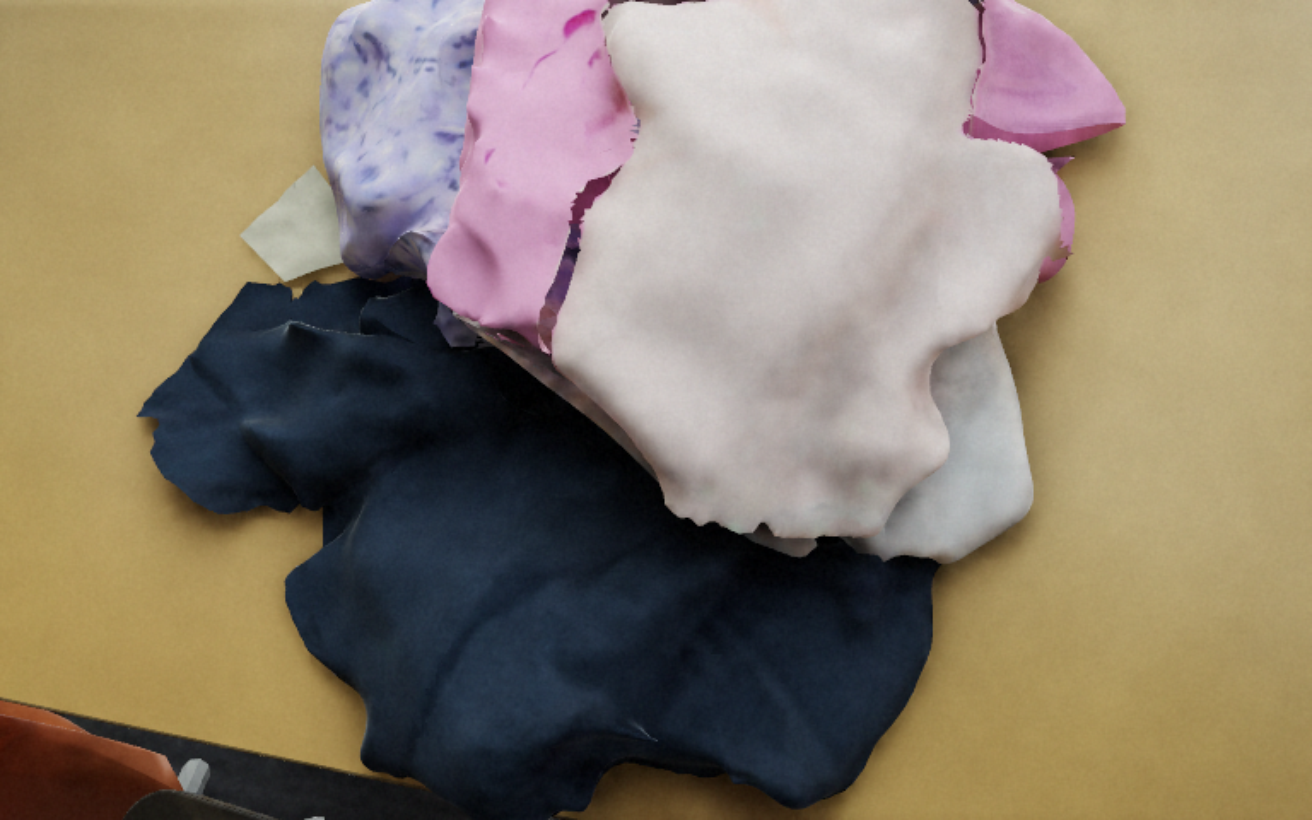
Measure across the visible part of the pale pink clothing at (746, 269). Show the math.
Actual size ≈ 18.3 cm
Edges: (574, 269), (1038, 269)
Size in pixels = 1038 - 574 = 464 px
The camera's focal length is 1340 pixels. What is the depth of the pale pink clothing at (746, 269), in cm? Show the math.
Depth = focal length * actual size / size in pixels = 1340 * 18.3 / 464 = 52.8 cm
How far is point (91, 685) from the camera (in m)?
0.610
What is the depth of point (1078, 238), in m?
0.589
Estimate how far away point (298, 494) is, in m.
0.604
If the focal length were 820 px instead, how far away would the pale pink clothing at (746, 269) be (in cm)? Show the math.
Depth = focal length * actual size / size in pixels = 820 * 18.3 / 464 = 32.3 cm
